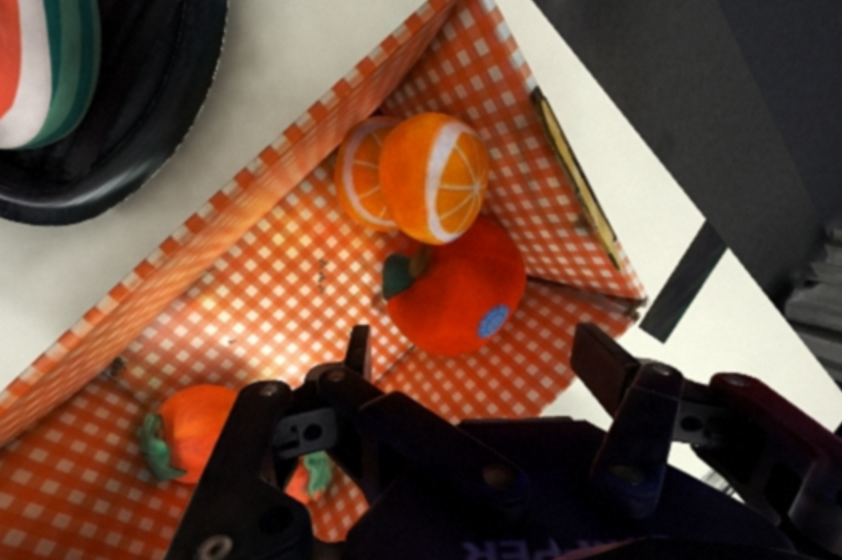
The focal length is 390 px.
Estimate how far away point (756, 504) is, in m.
0.10
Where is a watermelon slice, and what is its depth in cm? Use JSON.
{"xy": [32, 76], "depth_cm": 13.3}
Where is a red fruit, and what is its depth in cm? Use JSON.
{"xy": [489, 284], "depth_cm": 18.8}
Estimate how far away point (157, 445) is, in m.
0.18
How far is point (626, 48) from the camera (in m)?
1.13
